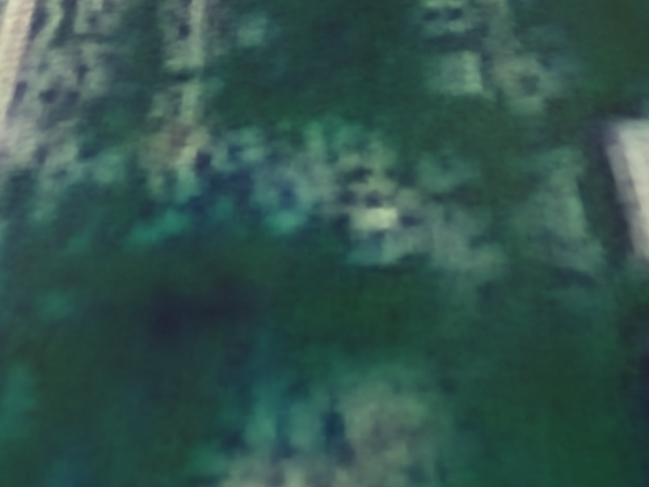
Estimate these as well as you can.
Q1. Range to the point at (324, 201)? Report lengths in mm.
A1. 114 millimetres or so.

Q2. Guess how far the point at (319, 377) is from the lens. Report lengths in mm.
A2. I'd say 99 millimetres.

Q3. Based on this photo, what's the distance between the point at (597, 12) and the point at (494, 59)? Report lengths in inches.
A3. Just about 0.7 inches.

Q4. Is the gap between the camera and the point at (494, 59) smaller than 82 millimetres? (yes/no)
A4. No.

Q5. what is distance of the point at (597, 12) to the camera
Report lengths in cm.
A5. 13.3 centimetres from the camera.

